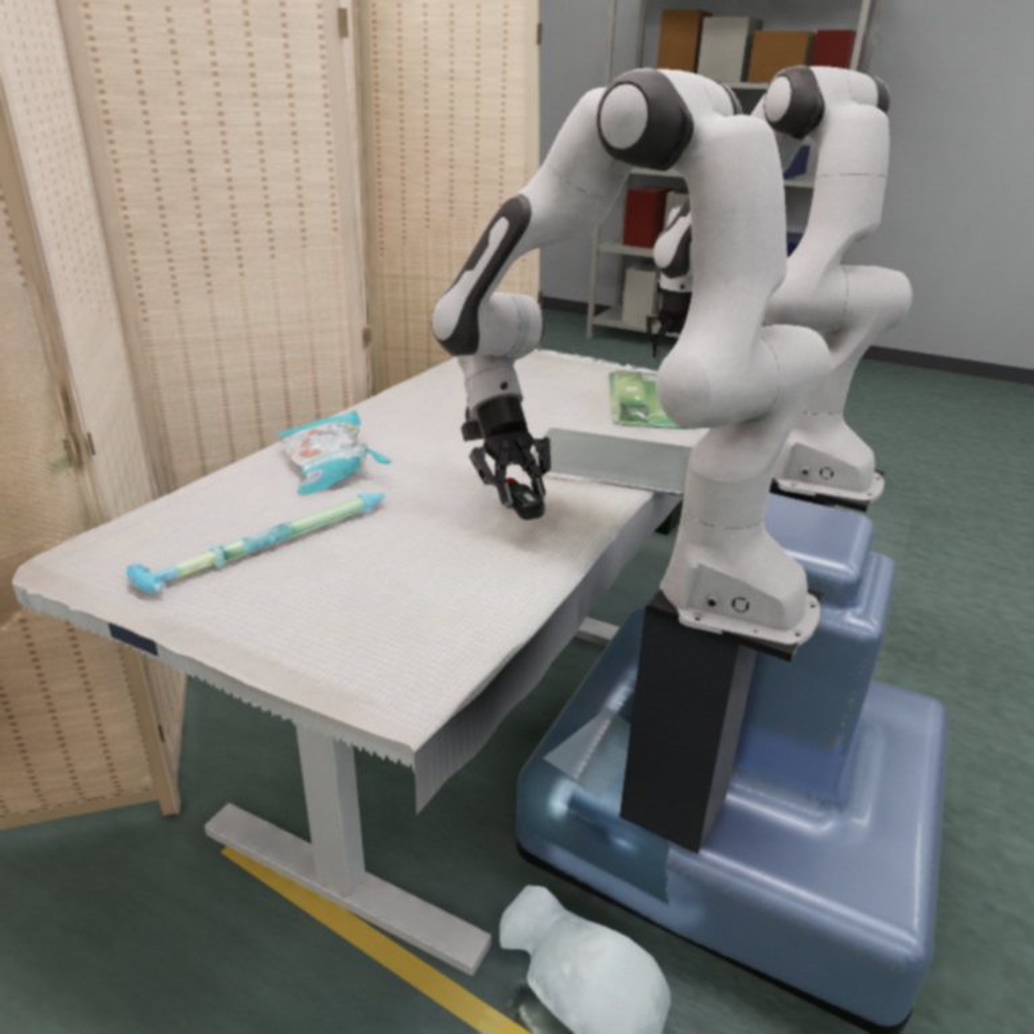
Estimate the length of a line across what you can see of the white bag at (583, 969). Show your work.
Real size ~ 15.9 cm
Edge pixels: (551, 1010), (615, 931)
Size in pixels = sqrt((615 - 551)**2 + (1010 - 931)**2) = 102 px
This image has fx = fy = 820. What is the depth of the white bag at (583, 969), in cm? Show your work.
Depth = focal length * real size / size in pixels = 820 * 15.9 / 102 = 127.8 cm
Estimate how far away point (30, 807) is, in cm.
160.5
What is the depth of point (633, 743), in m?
1.30
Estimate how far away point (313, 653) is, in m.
1.06
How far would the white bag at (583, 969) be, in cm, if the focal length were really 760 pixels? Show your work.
Depth = focal length * real size / size in pixels = 760 * 15.9 / 102 = 118.5 cm
